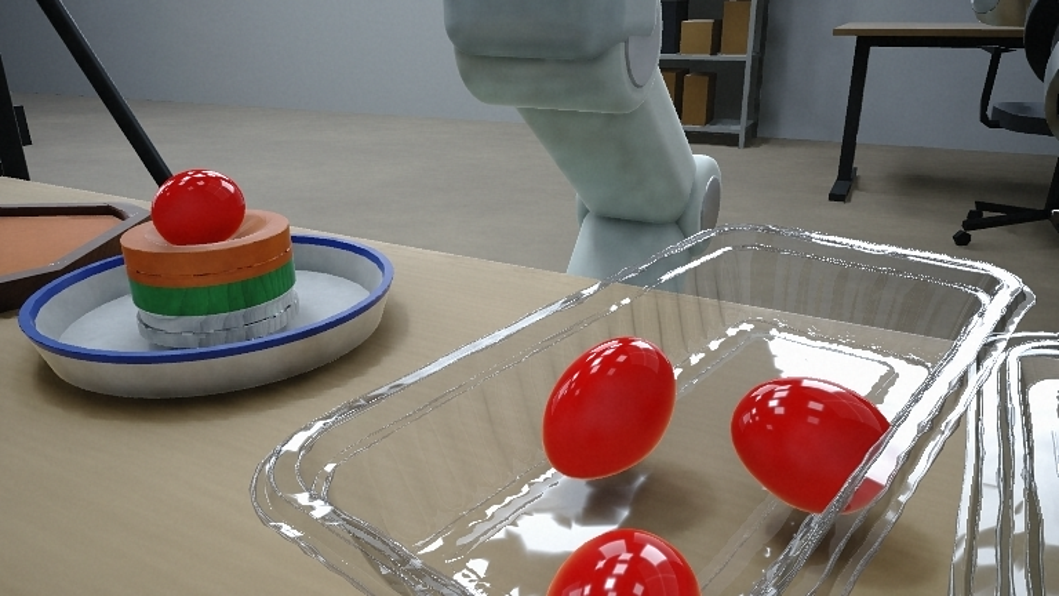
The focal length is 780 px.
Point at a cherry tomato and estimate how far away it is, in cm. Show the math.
Pixel: (589, 433)
Opposite edges: (575, 478), (644, 339)
Span in the image = √((644 - 575)² + (478 - 339)²) = 155 px
Physical span ≈ 3.7 cm
Depth = focal length × physical span / span in the image = 780 × 3.7 / 155 = 18.6 cm
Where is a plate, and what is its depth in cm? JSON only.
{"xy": [75, 326], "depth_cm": 28.3}
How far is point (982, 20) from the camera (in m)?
0.37
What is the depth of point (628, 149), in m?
0.95
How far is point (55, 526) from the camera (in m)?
0.18
